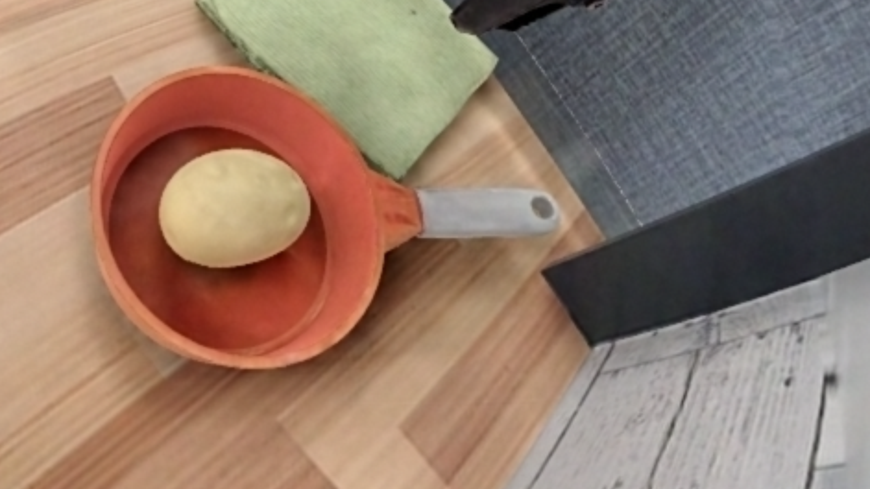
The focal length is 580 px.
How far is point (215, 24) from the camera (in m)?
0.191
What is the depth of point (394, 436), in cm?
18.1
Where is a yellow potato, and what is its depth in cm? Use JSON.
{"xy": [231, 226], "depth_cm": 13.8}
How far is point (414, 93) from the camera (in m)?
0.224
